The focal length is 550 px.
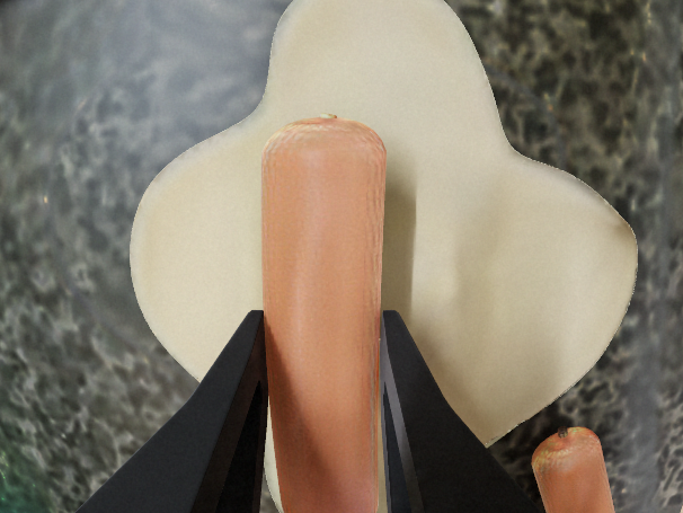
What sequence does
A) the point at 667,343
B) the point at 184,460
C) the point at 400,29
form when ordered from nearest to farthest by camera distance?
1. the point at 184,460
2. the point at 400,29
3. the point at 667,343

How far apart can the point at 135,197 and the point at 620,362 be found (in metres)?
0.163

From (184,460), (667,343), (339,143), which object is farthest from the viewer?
(667,343)

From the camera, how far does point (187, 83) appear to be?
0.146 m

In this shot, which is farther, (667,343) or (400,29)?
(667,343)

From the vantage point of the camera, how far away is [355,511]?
12.3cm

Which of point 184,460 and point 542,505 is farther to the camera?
point 542,505

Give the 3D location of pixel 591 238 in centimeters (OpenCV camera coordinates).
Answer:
(7.4, -0.5, 15.2)

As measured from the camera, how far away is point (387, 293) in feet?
0.495

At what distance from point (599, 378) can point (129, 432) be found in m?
0.160

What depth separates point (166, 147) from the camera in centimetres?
15.0

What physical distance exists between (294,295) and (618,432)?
0.450 feet

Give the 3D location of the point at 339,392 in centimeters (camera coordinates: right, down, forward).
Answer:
(0.0, 2.8, 11.2)

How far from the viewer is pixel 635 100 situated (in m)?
0.145

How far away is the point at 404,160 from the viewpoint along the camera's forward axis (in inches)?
5.60

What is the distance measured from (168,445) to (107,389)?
11.0 cm

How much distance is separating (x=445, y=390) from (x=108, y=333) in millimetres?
107

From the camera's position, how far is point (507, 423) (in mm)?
167

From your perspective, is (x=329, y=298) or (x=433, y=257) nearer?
(x=329, y=298)

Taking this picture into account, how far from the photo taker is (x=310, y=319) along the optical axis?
10.7 cm

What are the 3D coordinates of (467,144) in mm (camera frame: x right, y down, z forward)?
(34, -30, 143)

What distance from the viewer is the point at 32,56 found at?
0.471 feet

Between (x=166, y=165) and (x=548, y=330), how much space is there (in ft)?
0.406
